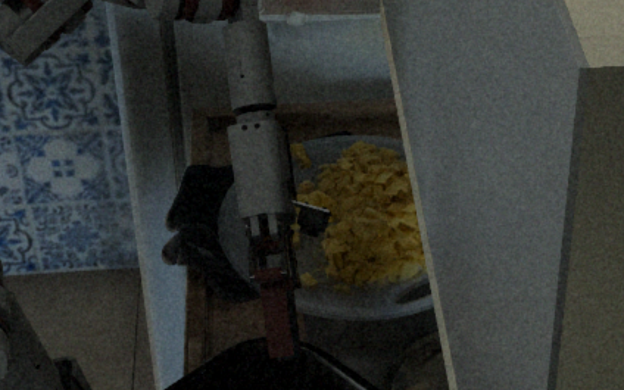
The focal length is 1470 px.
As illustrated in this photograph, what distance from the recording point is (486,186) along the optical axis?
2.133ft

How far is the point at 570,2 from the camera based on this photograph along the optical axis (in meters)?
0.479

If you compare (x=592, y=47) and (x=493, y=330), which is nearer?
(x=592, y=47)

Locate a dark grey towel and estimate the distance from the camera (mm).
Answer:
[187, 215], 1702 mm

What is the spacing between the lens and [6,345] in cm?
89.0

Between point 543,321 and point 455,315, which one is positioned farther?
point 455,315

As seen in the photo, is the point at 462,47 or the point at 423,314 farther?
the point at 423,314

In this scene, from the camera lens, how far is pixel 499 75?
0.596 meters

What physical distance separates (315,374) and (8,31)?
1.633 ft

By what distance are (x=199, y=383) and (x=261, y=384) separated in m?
0.073

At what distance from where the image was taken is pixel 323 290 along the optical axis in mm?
1622

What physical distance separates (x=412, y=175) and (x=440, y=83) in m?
0.175

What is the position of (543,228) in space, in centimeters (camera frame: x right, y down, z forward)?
(8.2, 1.2, 52.1)

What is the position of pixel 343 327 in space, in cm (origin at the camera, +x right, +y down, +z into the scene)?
(3.7, 15.5, 172.8)

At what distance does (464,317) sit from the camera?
0.752 m

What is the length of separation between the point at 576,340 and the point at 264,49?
0.817m

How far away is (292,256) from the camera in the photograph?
1303 mm

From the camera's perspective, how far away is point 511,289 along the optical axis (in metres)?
0.599
